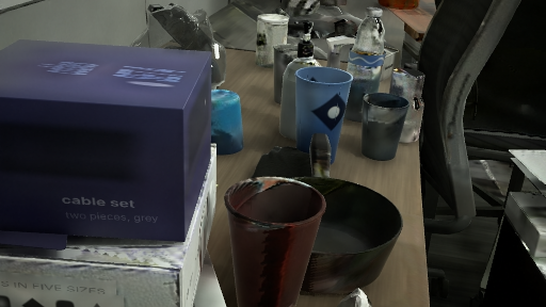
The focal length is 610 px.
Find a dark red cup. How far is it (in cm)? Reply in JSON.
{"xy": [270, 252], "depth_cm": 53.1}
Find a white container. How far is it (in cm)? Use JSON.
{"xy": [274, 34], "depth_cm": 136.6}
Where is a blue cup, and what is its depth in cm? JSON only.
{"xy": [319, 94], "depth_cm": 87.3}
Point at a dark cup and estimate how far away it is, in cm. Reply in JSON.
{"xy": [385, 136], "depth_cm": 94.6}
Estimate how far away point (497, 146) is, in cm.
183.1
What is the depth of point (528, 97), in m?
1.705
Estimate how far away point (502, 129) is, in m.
1.798
